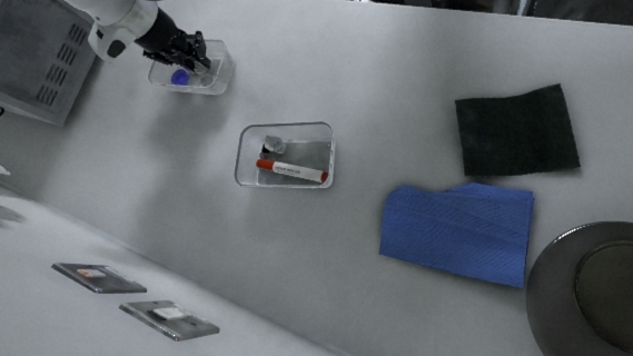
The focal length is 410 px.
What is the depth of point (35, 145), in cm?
96.3
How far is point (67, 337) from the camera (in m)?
0.335
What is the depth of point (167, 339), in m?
0.406
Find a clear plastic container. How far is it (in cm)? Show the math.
Location: (308, 147)
Opposite edges: (284, 187), (285, 122)
Span in the image = sqrt((285 - 284)**2 + (187 - 122)**2) = 65 px
True span ~ 11.3 cm
Depth = focal length * true span / span in the image = 410 * 11.3 / 65 = 71.3 cm
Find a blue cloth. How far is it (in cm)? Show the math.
Location: (427, 220)
Opposite edges: (450, 272), (462, 184)
Span in the image = sqrt((462 - 450)**2 + (272 - 184)**2) = 89 px
True span ~ 12.4 cm
Depth = focal length * true span / span in the image = 410 * 12.4 / 89 = 57.1 cm
